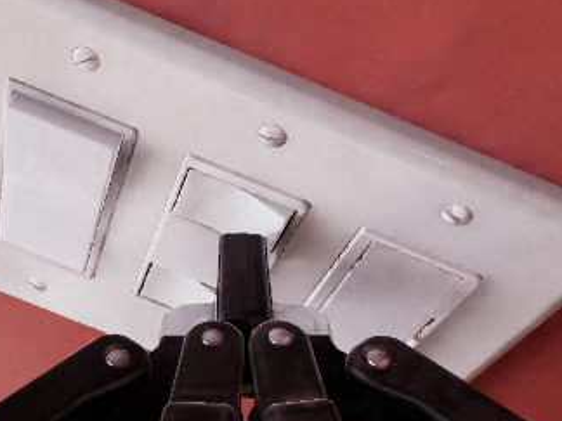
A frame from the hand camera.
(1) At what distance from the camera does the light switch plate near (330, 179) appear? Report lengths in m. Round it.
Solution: The light switch plate near (330, 179) sits about 0.18 meters away.
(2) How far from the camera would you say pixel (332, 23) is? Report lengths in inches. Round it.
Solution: Estimated at 6 inches.
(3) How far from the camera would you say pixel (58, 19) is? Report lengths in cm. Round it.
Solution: The depth is 16 centimeters.
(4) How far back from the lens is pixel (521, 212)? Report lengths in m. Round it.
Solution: It's 0.17 meters away.
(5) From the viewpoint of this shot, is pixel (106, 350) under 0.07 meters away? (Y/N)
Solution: N
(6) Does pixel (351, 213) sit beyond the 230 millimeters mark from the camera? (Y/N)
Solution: N
